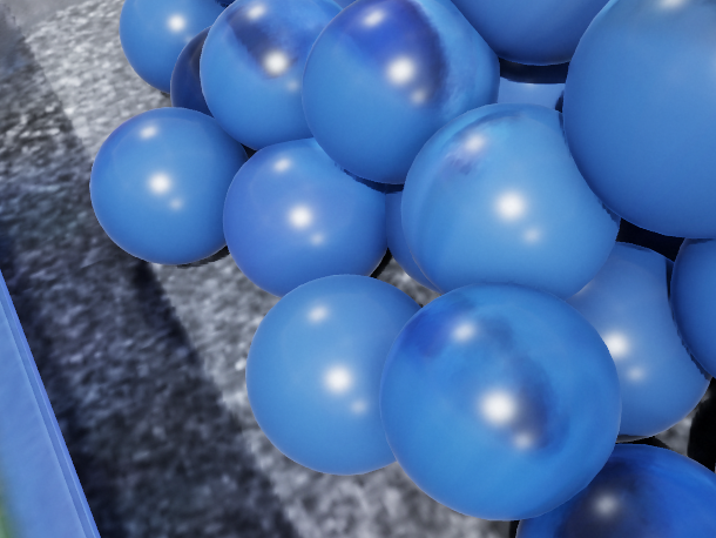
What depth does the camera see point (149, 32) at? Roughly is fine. 35 centimeters
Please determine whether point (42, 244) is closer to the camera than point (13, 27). yes
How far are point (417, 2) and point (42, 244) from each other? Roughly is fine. 20 centimeters
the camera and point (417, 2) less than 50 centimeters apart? yes
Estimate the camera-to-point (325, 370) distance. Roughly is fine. 22 centimeters
